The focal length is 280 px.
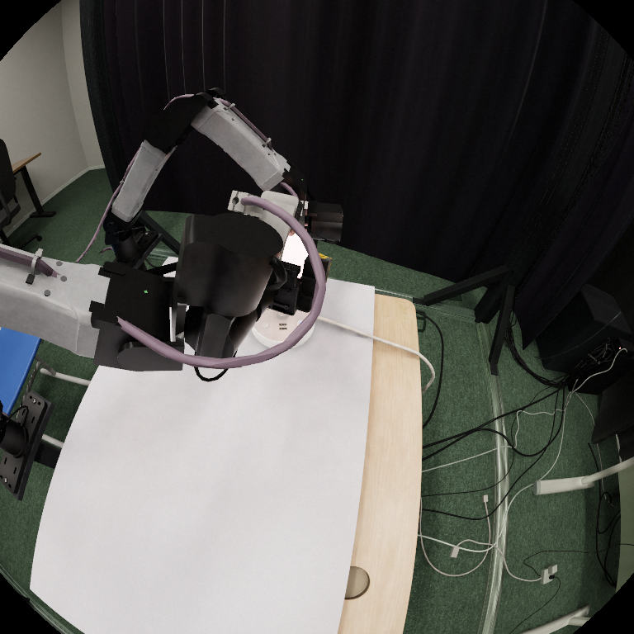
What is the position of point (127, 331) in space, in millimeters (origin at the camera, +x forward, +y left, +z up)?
(165, 132, -10)

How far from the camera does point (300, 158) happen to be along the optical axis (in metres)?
1.33

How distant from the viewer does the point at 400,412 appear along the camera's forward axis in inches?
17.25

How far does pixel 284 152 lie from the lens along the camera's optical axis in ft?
4.37

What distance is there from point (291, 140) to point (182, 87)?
2.611 ft

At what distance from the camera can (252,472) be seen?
1.128 ft

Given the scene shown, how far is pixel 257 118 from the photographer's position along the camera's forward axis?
3.981 feet

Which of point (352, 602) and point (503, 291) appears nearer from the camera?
point (352, 602)

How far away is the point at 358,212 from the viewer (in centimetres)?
145.9

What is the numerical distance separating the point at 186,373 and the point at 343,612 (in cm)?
44.9

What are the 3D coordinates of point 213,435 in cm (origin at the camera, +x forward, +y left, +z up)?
(37.2, 15.4, -17.6)

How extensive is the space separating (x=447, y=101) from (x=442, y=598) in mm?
1961

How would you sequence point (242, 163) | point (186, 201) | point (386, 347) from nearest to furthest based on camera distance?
point (242, 163) → point (386, 347) → point (186, 201)

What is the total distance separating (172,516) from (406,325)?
53.9cm

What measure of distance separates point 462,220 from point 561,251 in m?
0.59

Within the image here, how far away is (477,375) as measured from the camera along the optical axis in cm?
117.5

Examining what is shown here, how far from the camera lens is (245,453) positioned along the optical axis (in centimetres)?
36.0

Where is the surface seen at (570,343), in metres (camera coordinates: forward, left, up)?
(1.006, -1.285, -0.132)

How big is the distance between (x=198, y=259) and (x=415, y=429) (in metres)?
0.41

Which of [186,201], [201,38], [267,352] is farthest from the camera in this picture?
[186,201]

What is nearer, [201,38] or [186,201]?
[201,38]

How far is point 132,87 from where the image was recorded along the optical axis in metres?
1.10

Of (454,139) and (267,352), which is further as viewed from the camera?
(454,139)
